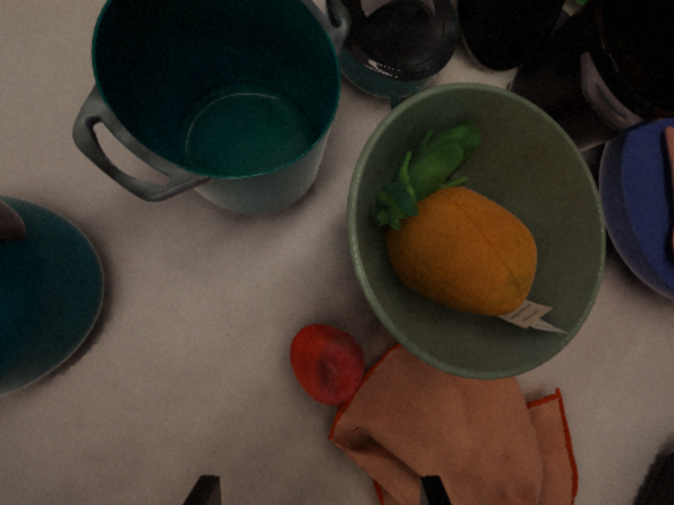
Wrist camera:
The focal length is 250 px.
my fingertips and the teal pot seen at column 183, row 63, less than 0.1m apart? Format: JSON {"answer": false}
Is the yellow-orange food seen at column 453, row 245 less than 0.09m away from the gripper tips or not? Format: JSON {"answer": false}
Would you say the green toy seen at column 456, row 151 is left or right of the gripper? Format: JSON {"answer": "right"}
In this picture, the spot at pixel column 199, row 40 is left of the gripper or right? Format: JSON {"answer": "left"}
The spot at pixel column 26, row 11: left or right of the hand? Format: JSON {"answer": "left"}
